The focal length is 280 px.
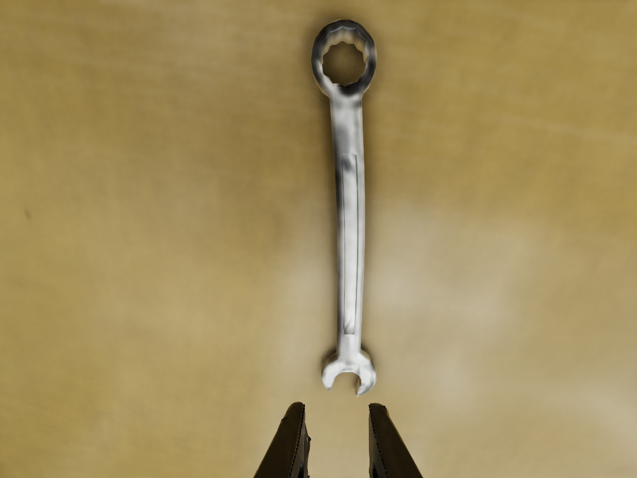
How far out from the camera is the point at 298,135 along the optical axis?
0.375 ft

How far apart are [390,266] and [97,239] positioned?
14.5 cm

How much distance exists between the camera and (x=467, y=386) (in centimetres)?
16.0

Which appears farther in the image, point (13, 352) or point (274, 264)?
point (13, 352)

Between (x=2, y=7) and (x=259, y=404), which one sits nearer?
(x=2, y=7)

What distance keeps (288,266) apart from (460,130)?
0.095 m

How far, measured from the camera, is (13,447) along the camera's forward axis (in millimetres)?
205

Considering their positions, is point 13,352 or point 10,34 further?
point 13,352

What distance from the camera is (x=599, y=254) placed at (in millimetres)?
127

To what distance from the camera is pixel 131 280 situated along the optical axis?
14.5 cm

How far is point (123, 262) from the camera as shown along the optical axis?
14.1 centimetres

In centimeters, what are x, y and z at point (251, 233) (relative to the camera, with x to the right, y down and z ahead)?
(-3.2, -0.3, 13.1)

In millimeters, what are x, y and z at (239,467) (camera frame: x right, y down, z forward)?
(-57, 164, 199)

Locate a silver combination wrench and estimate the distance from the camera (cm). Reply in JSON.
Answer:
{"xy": [351, 325], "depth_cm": 13.9}

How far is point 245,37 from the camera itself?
0.337 feet

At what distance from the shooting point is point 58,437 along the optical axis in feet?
0.648

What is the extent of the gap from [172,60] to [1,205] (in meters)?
0.113

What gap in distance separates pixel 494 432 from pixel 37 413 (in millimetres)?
303
